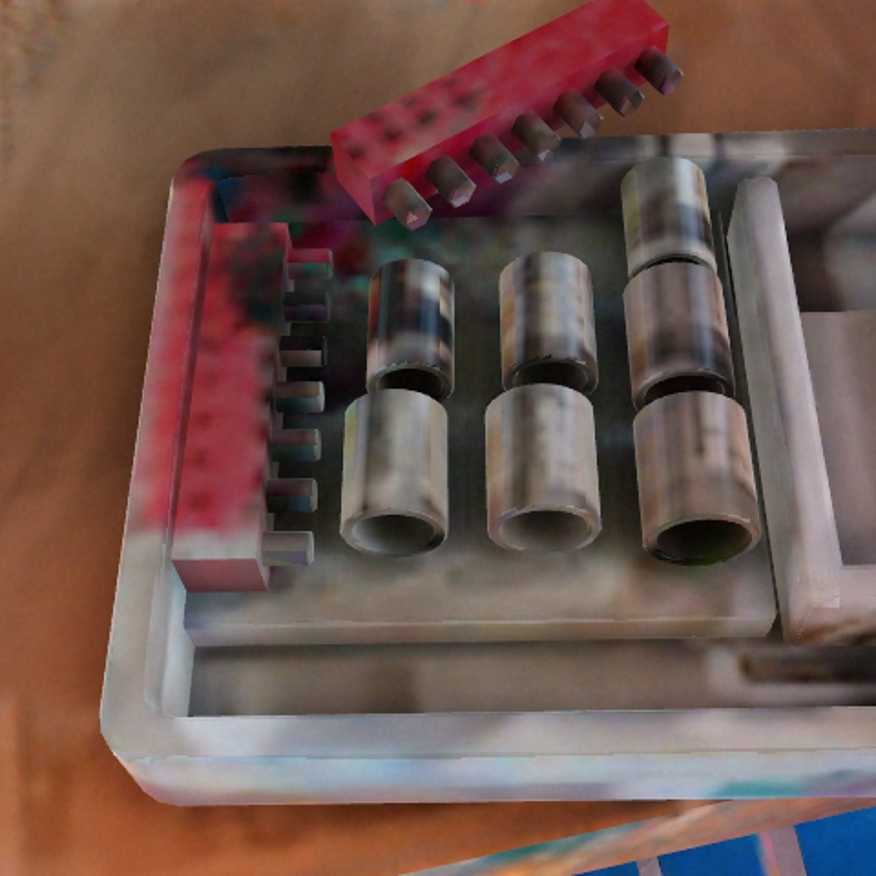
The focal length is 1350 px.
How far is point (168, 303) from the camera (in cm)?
22.9
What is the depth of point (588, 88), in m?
0.24
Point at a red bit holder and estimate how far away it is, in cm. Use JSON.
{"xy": [216, 453], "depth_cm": 21.4}
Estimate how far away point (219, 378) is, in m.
0.22
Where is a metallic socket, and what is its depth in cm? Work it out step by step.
Pixel: (557, 353)
Endpoints: (500, 323), (594, 323)
Size in pixels = 594 - 500 = 94 px
Physical size ~ 1.6 cm
Depth = focal length * physical size / size in pixels = 1350 * 1.6 / 94 = 23.0 cm
